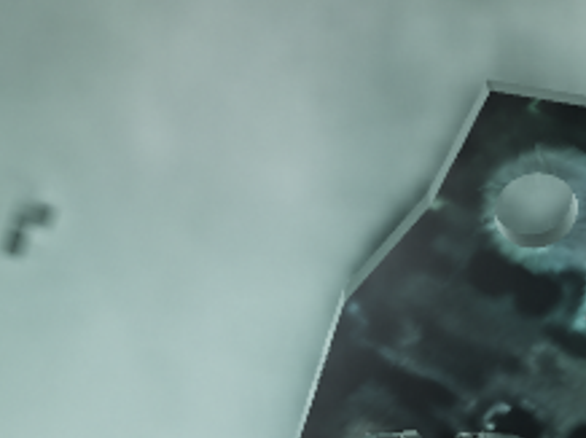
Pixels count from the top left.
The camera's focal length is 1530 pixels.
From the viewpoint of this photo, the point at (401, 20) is 115 mm away.
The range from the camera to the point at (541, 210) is 122 mm.
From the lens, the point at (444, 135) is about 120 mm away.
